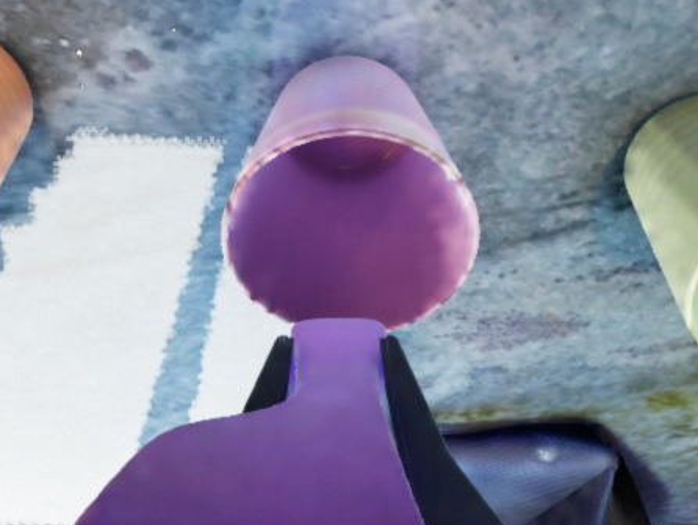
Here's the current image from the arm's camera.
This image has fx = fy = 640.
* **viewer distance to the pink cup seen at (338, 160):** 10.5 inches.
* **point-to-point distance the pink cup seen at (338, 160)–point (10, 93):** 5.0 inches.
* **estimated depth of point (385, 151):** 10.3 inches.
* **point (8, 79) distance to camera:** 8.7 inches.
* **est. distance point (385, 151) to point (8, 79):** 5.7 inches.
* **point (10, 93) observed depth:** 8.7 inches.
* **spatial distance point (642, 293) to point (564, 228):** 2.4 inches.
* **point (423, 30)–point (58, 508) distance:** 15.0 inches.
